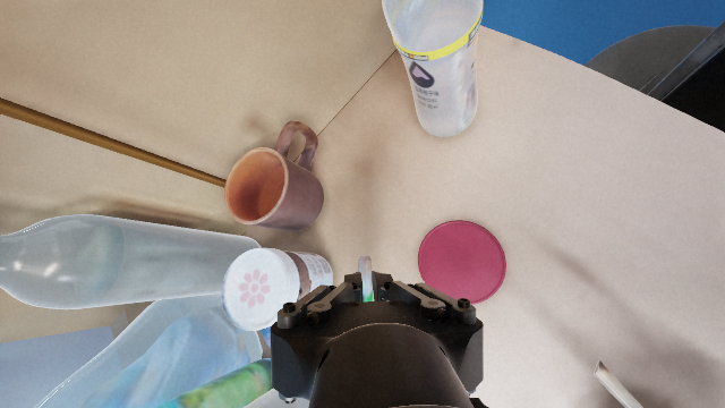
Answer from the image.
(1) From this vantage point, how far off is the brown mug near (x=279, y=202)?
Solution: 0.295 m.
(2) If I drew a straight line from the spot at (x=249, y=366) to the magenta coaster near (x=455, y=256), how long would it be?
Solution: Around 0.280 m, point to point.
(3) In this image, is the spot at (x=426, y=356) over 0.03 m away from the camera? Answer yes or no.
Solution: yes
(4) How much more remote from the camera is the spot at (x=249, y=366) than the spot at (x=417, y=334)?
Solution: The spot at (x=249, y=366) sits 0.235 m further back.
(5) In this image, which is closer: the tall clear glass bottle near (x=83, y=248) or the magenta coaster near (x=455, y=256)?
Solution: The nearer one is the tall clear glass bottle.
